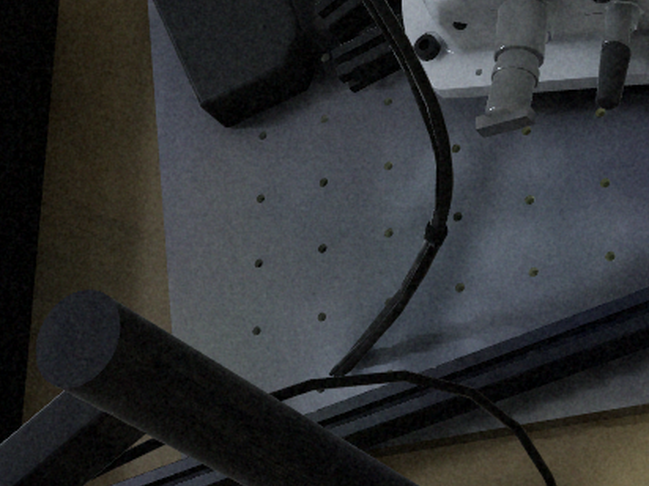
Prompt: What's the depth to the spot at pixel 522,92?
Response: 33.3 in or so.

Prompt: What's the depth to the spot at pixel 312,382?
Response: 27.0 in or so.

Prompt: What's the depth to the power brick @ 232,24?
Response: 41.2 in or so.

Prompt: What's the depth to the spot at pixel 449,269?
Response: 37.1 in or so.

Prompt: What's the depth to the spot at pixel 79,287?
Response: 42.5 in or so.

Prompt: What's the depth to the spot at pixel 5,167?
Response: 43.0 in or so.

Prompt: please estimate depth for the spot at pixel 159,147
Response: The depth is 42.4 in.

